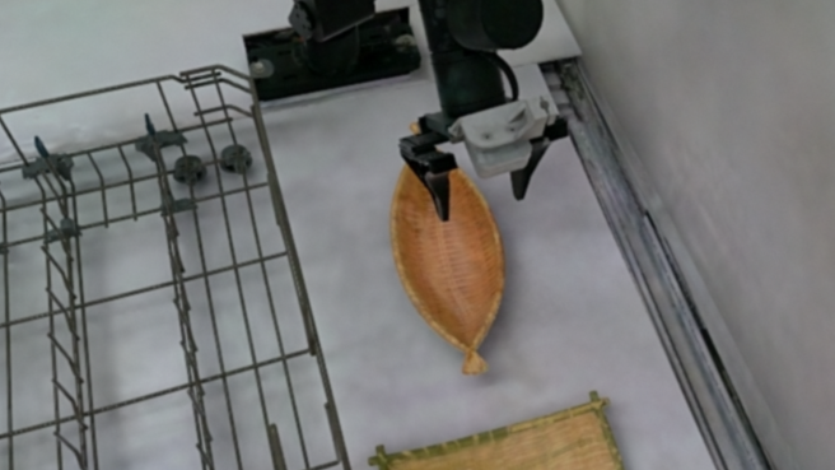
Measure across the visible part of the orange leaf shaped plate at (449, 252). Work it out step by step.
True size ≈ 10.5 cm
Edges: (397, 269), (505, 269)
Size in pixels = 505 − 397 = 108 px
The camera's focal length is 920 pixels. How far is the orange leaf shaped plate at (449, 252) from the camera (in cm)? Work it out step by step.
Distance from the camera = focal length × true size ÷ size in pixels = 920 × 10.5 ÷ 108 = 89.4 cm
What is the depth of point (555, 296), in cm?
92.9
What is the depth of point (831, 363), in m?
0.742
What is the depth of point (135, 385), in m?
0.867
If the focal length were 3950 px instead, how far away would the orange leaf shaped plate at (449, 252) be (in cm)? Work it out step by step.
Distance from the camera = focal length × true size ÷ size in pixels = 3950 × 10.5 ÷ 108 = 384.0 cm
